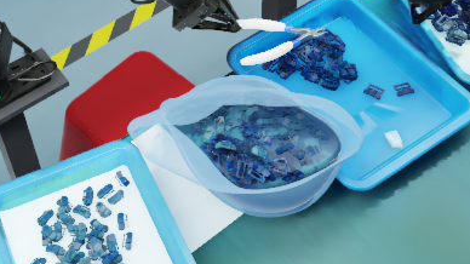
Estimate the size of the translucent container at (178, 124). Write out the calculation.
Actual span ≈ 25.1 cm
Edges: (179, 96), (331, 182)
Span in pixels = √((331 − 179)² + (182 − 96)²) = 175 px
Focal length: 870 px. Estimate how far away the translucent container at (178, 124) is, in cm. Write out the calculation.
Depth = focal length × actual span ÷ span in pixels = 870 × 25.1 ÷ 175 = 124.8 cm
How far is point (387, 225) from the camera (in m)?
1.256
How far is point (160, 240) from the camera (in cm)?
126.9
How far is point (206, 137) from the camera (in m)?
1.282
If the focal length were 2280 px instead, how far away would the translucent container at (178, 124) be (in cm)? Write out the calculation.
Depth = focal length × actual span ÷ span in pixels = 2280 × 25.1 ÷ 175 = 327.0 cm
